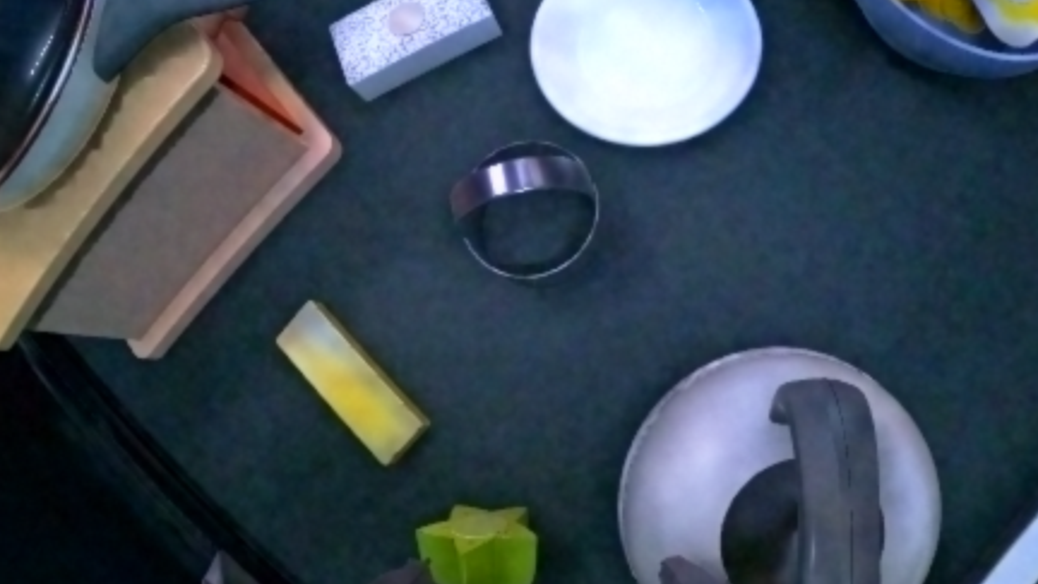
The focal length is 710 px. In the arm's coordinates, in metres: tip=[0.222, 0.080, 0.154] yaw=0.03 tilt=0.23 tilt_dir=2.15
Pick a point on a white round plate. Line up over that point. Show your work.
White round plate: at (661, 22)
Where the gripper would land: (583, 526)
Offset right in the image ≈ 0.036 m
Offset up in the image ≈ 0.217 m
Image right, in the arm's axes = (cos(yaw), sin(yaw)) = (cos(0.03), sin(0.03)) = (1.000, 0.030)
Image up, in the arm's axes = (-sin(yaw), cos(yaw)) = (-0.030, 1.000)
Move = offset right × image right + offset up × image up = 0.036 × (1.000, 0.030) + 0.217 × (-0.030, 1.000) = (0.029, 0.218) m
New position = tip + move = (0.222, 0.080) + (0.029, 0.218) = (0.251, 0.298) m
Length of the move = √(0.029² + 0.218²) = 0.220 m
Lined up already (within 0.02 m)? 0.220 ≥ 0.02, so no
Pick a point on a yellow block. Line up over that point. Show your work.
Yellow block: at (380, 433)
Where the gripper would land: (583, 526)
Offset right in the image ≈ -0.085 m
Offset up in the image ≈ 0.038 m
Image right, in the arm's axes = (cos(yaw), sin(yaw)) = (cos(0.03), sin(0.03)) = (1.000, 0.030)
Image up, in the arm's axes = (-sin(yaw), cos(yaw)) = (-0.030, 1.000)
Move = offset right × image right + offset up × image up = -0.085 × (1.000, 0.030) + 0.038 × (-0.030, 1.000) = (-0.086, 0.035) m
New position = tip + move = (0.222, 0.080) + (-0.086, 0.035) = (0.136, 0.115) m
Length of the move = √((-0.086)² + 0.035²) = 0.093 m
Lined up already (within 0.02 m)? 0.093 ≥ 0.02, so no
